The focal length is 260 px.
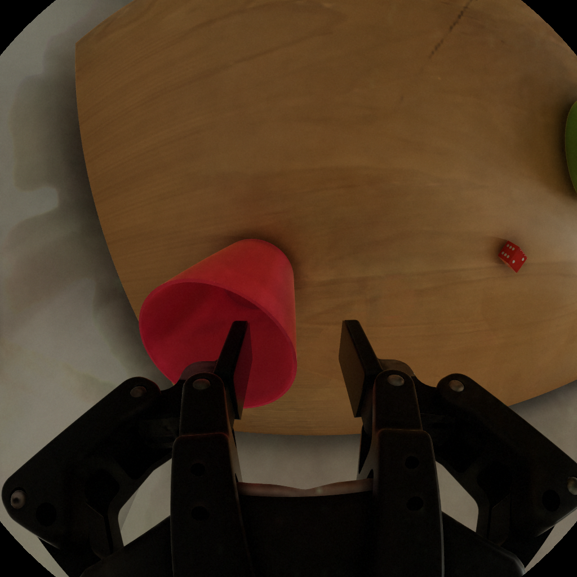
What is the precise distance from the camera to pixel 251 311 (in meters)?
0.191

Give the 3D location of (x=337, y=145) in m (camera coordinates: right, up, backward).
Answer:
(0.029, 0.085, -0.135)

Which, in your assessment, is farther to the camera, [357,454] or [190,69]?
[357,454]

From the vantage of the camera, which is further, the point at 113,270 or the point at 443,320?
the point at 113,270

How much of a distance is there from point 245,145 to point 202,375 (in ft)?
0.445

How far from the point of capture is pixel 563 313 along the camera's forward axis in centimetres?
15.6

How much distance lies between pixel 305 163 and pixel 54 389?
0.272 meters

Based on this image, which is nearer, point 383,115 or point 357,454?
point 383,115

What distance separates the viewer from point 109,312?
236 millimetres

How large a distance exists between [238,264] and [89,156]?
181 mm

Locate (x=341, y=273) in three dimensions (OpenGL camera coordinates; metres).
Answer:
(0.036, 0.010, -0.174)

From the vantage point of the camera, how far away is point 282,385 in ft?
0.383

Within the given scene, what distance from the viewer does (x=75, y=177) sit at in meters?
0.181

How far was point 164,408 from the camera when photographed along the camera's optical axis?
60 millimetres

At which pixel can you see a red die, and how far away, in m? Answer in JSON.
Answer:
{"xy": [513, 250], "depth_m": 0.132}

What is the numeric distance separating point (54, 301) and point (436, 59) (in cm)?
34.8

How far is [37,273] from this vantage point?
0.472 ft

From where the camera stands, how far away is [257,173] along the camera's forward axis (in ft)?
0.488
